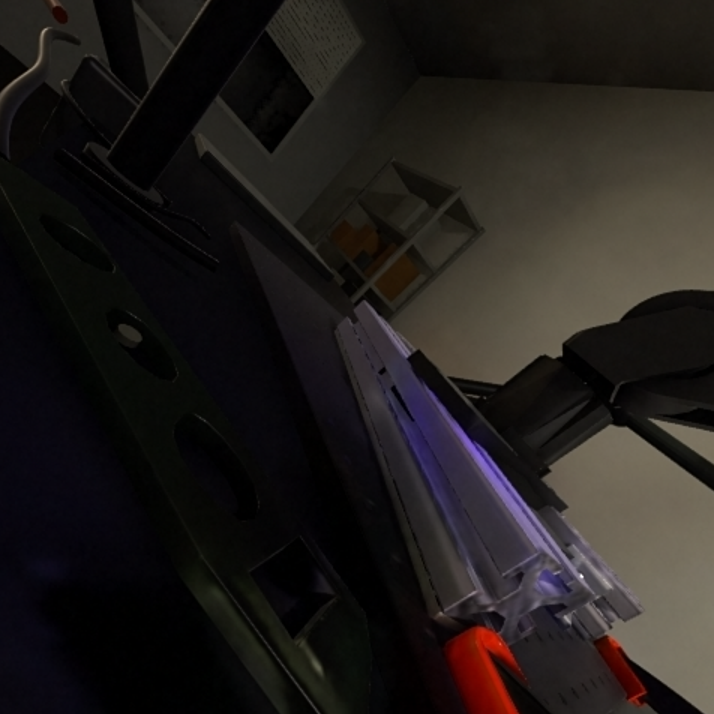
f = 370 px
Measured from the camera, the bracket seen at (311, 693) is 6.7 cm away.
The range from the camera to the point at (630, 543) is 125.8 cm.
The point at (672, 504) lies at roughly 126.1 cm from the camera.
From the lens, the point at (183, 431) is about 11.0 cm away.
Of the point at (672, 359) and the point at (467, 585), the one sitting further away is the point at (672, 359).
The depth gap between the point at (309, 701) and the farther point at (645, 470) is 128.9 cm.
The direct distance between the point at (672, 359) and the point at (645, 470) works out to 148.6 cm.
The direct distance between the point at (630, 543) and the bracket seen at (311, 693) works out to 162.5 cm.
